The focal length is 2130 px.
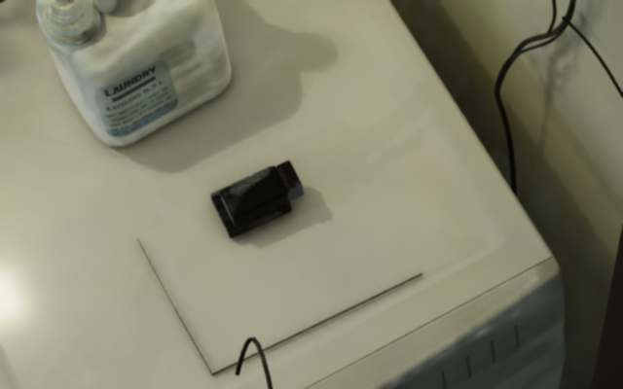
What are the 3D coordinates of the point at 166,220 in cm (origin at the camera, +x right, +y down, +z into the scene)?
(-17.5, 3.1, 257.8)

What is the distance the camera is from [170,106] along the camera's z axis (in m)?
2.590

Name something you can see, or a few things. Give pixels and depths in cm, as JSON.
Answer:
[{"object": "small black block", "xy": [269, 192], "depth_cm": 252.5}]

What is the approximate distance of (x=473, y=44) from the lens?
2.839 m

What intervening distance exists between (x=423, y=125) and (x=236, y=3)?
0.966ft

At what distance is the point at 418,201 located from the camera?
8.422 feet

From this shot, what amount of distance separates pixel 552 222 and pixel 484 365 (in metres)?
0.409

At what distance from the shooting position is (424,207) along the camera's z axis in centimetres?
256.3

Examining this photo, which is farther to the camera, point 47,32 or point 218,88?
point 218,88

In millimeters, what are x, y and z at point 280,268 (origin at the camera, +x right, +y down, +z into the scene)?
(-37, 89, 2543)

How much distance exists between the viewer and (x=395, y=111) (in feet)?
8.588

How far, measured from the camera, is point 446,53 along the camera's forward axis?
298.9cm

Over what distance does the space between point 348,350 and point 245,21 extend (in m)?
0.460

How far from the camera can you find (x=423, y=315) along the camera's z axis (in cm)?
250.5

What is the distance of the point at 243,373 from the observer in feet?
8.177

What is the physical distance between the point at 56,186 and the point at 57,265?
10.6cm
